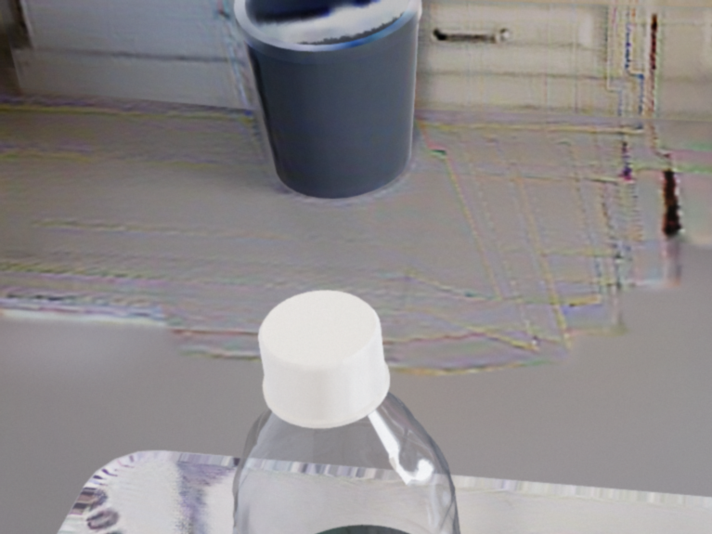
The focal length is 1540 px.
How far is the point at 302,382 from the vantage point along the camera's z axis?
0.380 meters

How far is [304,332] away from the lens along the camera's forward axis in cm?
38.7

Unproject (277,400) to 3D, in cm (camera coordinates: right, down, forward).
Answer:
(-2.0, 3.4, 39.1)

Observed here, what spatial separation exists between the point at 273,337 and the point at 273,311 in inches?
0.40

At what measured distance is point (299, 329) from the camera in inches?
15.28

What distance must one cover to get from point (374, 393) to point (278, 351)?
2.7 cm

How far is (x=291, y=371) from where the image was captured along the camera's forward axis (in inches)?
14.91

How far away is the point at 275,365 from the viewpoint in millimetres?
381

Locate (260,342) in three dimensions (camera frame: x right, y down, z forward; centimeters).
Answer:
(-2.4, 1.9, 38.7)

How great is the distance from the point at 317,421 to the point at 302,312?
2.8cm

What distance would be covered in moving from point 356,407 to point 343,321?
0.071 feet

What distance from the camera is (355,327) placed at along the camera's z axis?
387 mm

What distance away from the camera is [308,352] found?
38.1cm

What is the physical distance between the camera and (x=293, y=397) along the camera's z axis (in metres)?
0.385

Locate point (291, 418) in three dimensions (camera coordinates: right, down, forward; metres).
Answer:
(-0.016, 0.038, 0.389)

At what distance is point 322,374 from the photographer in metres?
0.377
